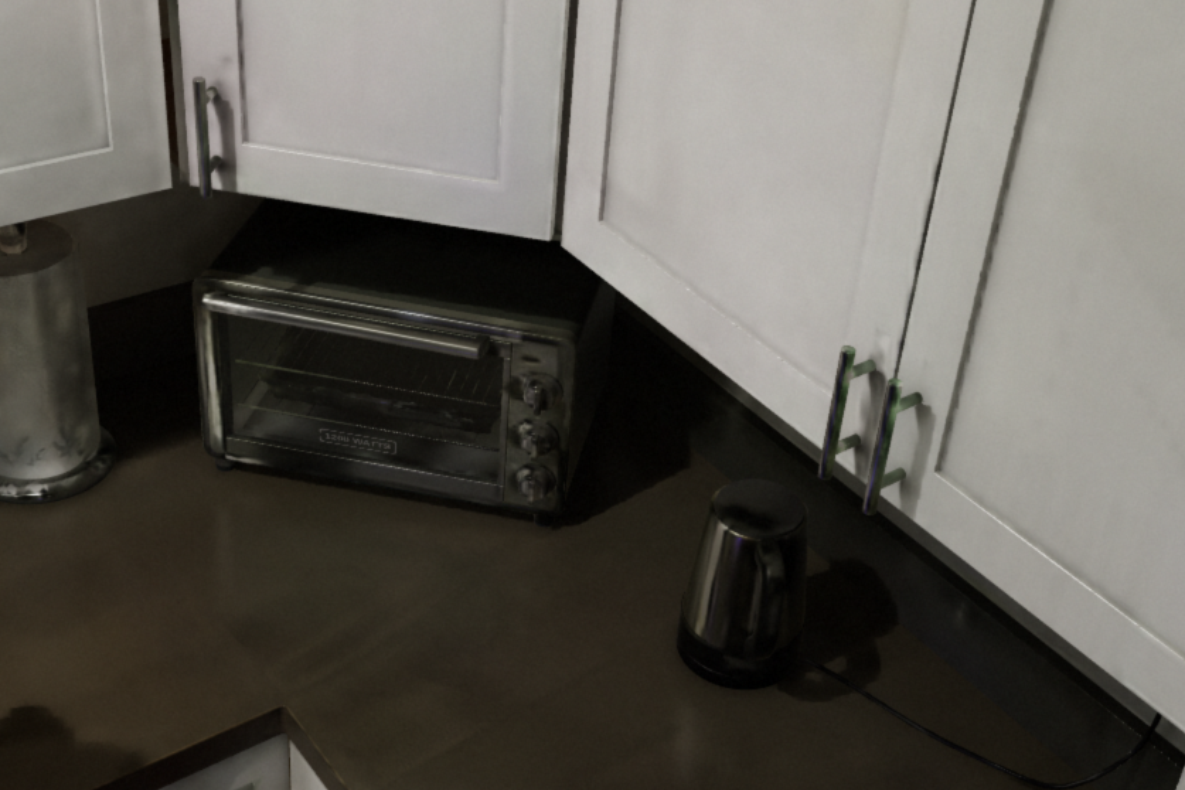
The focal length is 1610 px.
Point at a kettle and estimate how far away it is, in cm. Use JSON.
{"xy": [739, 548], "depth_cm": 166.1}
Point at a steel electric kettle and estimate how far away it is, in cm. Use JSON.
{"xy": [745, 673], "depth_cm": 172.6}
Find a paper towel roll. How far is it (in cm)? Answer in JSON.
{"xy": [31, 402], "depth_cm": 179.5}
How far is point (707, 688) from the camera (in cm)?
173.5
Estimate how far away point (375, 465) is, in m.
1.899
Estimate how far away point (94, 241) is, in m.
1.981
